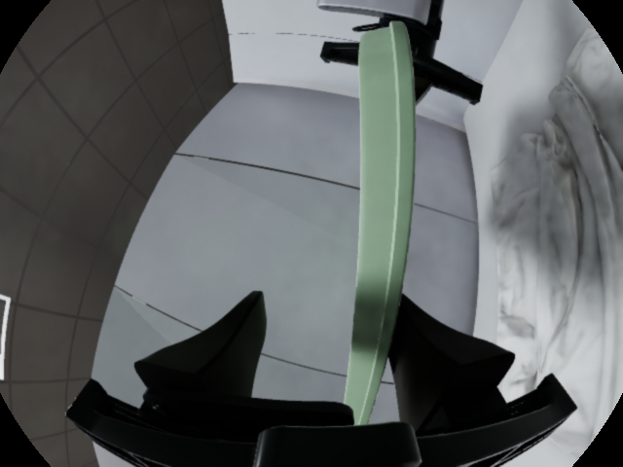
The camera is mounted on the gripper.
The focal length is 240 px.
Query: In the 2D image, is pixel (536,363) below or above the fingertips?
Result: below
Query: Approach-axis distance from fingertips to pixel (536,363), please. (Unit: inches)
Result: 1.5
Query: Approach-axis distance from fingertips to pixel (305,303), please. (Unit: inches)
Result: 11.3
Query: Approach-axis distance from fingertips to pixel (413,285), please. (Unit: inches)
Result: 12.1
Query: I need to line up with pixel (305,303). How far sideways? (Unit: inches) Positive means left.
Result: +0.9
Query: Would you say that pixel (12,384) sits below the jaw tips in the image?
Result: yes
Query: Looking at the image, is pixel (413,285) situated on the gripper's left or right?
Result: right
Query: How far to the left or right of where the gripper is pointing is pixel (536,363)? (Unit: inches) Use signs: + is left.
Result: -12.9
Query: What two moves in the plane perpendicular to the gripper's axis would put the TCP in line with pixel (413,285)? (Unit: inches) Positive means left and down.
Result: [-7.9, +7.2]
